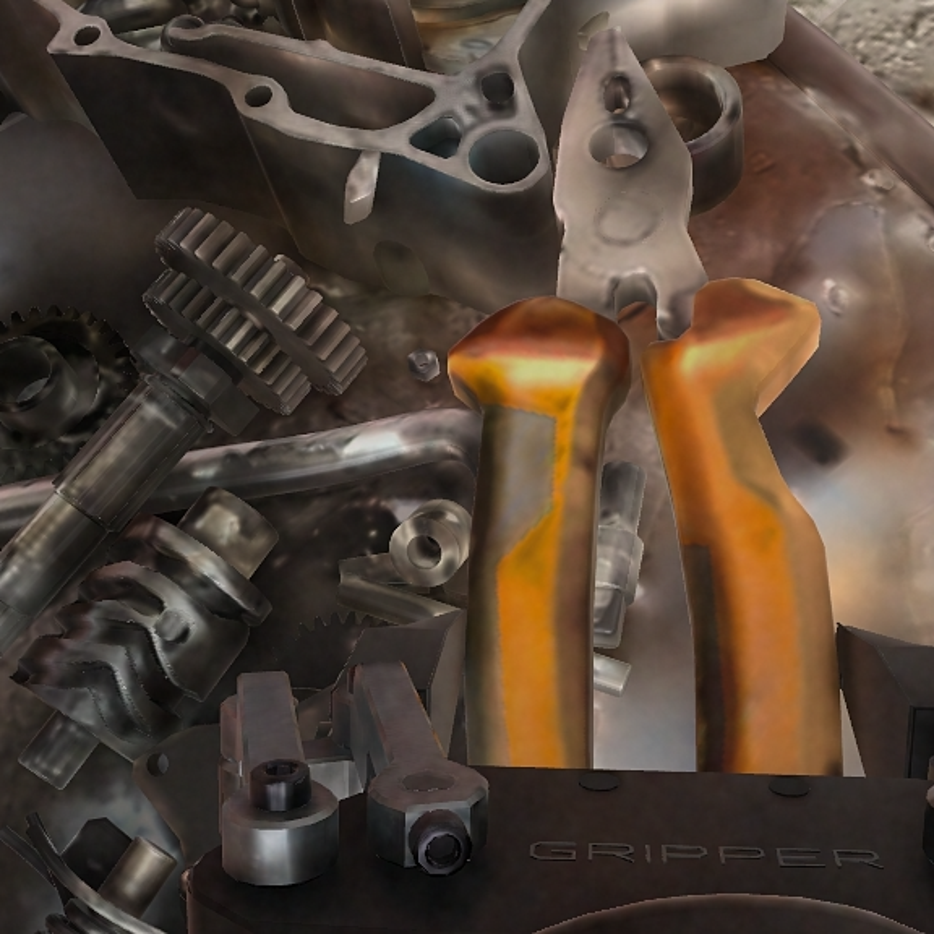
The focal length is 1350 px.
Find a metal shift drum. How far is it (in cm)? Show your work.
Position in the image: (197, 589)
Edge pixels: (35, 773), (252, 507)
Apparent span = √((252 − 35)² + (773 − 507)²) = 343 px
Physical span ≈ 7.8 cm
Depth = focal length × physical span / apparent span = 1350 × 7.8 / 343 = 30.7 cm
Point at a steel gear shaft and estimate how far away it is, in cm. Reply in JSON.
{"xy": [273, 360], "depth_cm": 34.4}
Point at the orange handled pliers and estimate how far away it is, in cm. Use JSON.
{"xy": [565, 349], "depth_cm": 25.4}
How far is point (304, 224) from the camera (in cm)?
38.5
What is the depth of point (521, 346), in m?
0.26
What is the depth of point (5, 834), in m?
0.31
